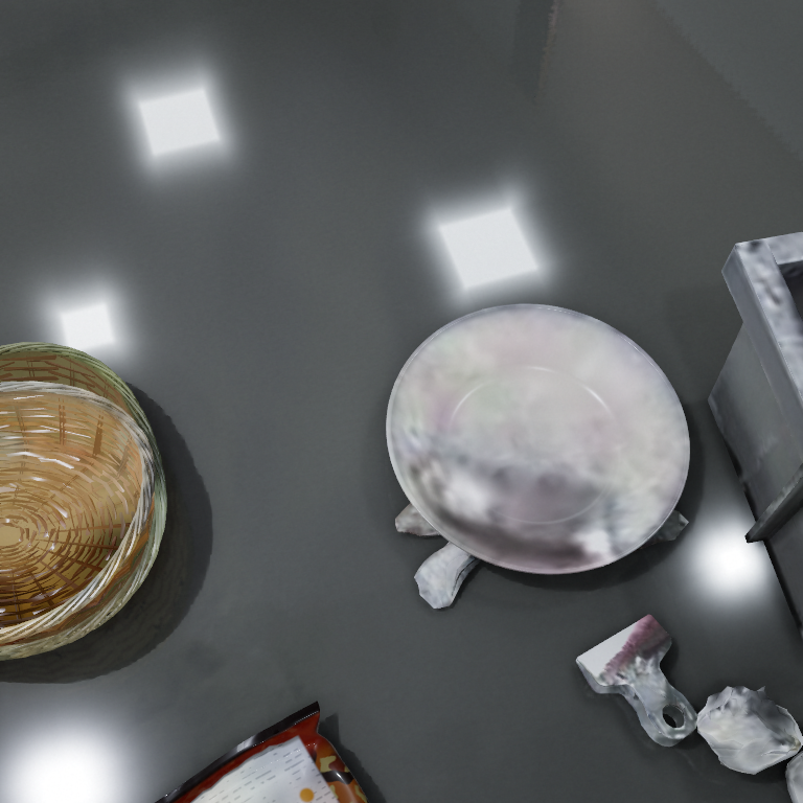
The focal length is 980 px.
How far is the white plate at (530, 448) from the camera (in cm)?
68.3
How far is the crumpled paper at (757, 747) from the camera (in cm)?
59.3
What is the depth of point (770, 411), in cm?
63.9
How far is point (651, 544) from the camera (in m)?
0.69
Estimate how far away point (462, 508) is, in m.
0.68
